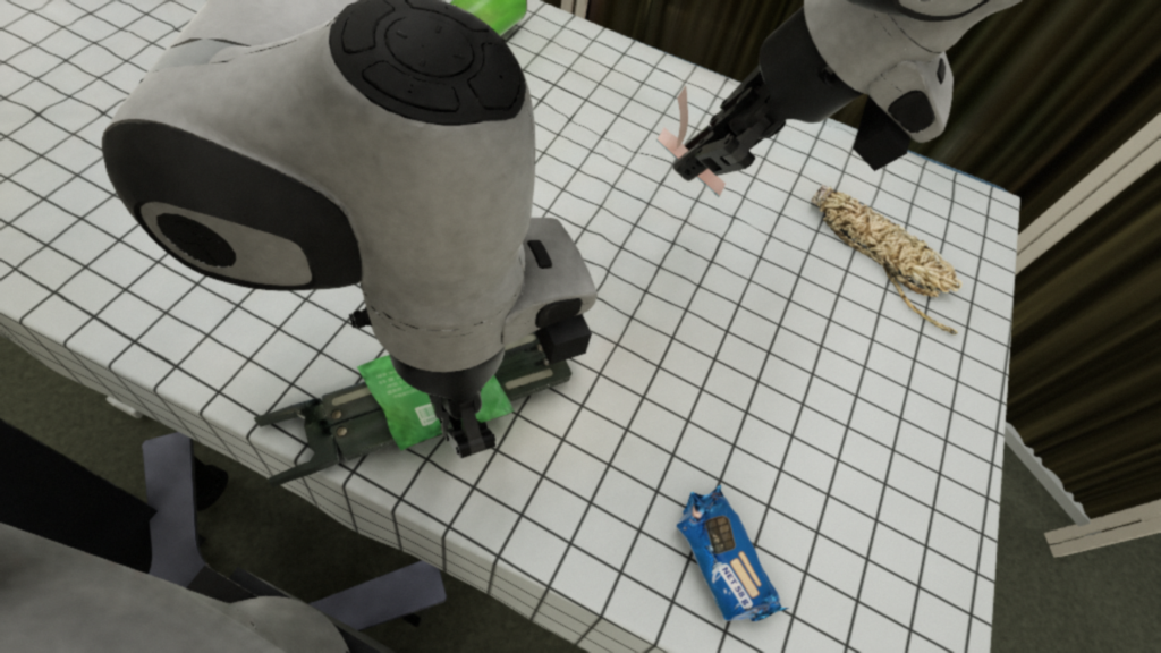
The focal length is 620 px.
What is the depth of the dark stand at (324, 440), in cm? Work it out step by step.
Physical size ≈ 6.0 cm
Edge pixels: (310, 399), (333, 465)
Size in the image = √((333 - 310)² + (465 - 399)²) = 70 px
Distance from the camera = focal length × physical size / size in the image = 620 × 6.0 / 70 = 53.1 cm
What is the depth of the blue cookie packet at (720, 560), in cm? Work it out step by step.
Physical size ≈ 4.6 cm
Edge pixels: (701, 571), (751, 544)
Size in the image = √((751 - 701)² + (571 - 544)²) = 57 px
Distance from the camera = focal length × physical size / size in the image = 620 × 4.6 / 57 = 50.0 cm
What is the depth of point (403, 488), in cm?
51.7
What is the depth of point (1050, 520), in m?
1.374
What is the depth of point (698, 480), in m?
0.555
